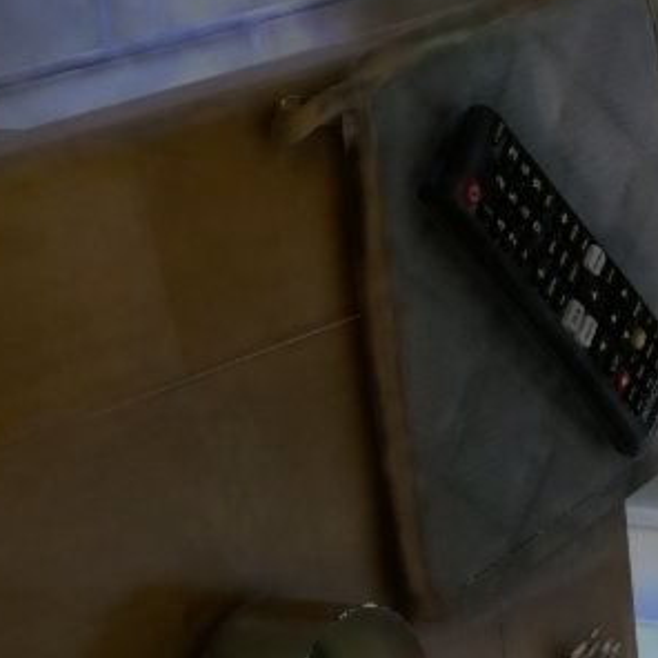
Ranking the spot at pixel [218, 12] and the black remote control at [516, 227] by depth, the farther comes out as the spot at pixel [218, 12].
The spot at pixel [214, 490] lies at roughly 1.35 meters from the camera.
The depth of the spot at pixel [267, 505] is 1.37 meters.
